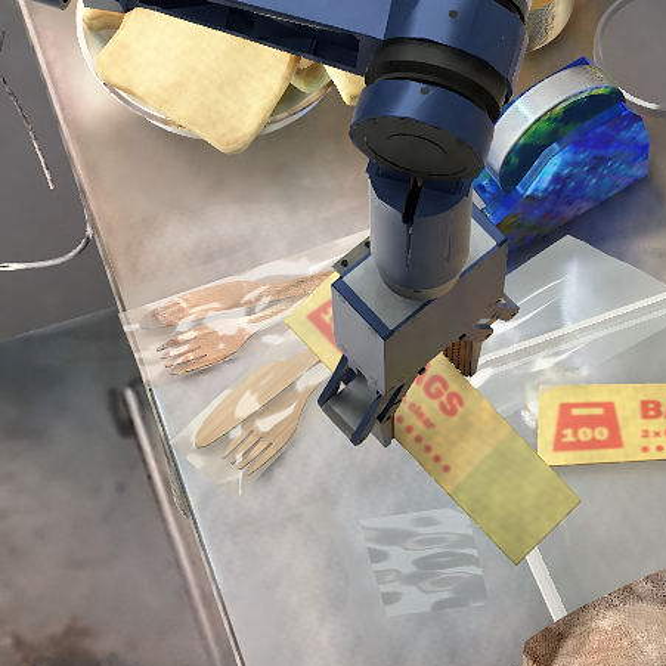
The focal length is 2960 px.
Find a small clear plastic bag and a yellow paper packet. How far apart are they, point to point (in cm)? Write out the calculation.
Small clear plastic bag: at (423, 550), depth ≈ 170.1 cm
Yellow paper packet: at (455, 452), depth ≈ 161.0 cm
Difference in the image plane ≈ 6.3 cm
Depth difference = 170.1 − 161.0 = 9.1 cm
Straight-line distance = √(difference in the image plane² + depth difference²) = √(6.3² + 9.1²) = 11.1 cm
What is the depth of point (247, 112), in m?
1.76
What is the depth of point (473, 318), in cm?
151.2
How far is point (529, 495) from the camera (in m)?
1.60
